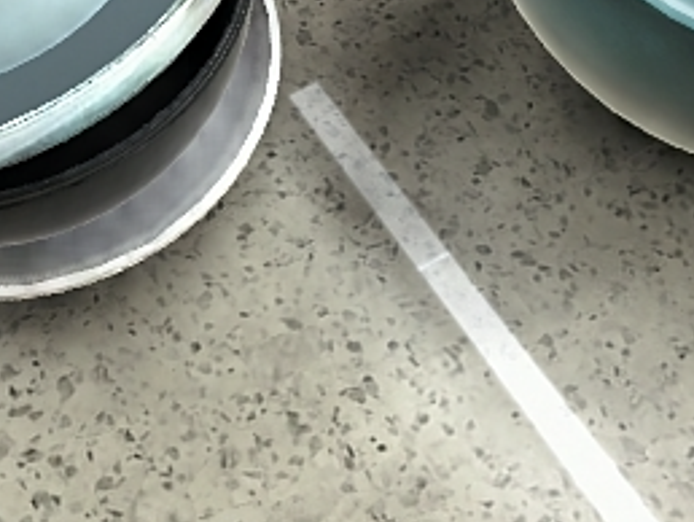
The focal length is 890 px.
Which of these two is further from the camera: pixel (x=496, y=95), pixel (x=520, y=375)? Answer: Pixel (x=496, y=95)
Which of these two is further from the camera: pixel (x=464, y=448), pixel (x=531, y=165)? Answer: Pixel (x=531, y=165)
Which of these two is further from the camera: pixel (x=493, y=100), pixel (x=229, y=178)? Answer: Pixel (x=493, y=100)
